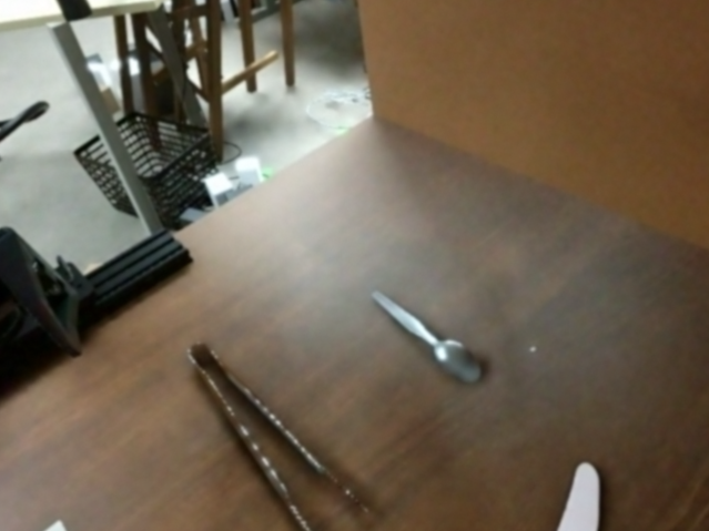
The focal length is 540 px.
Work out whether the silver utensil at <453, 356> or the plastic knife at <579, 511> is the more distant one.
(a) the silver utensil
(b) the plastic knife
a
Which is further off, point <52, 490> or point <670, 226>?
(a) point <52, 490>
(b) point <670, 226>
b
Any idea how far the plastic knife at <579, 511> is from point <49, 28>?
(a) 161.4 cm
(b) 369.1 cm
(c) 244.1 cm
a
How much extra depth does point <641, 241> have over point <305, 458>?
(a) 20.9 cm
(b) 12.7 cm
b
Which has the larger distance to the camera, point <477, 458> or point <49, 28>?
(a) point <49, 28>
(b) point <477, 458>
a
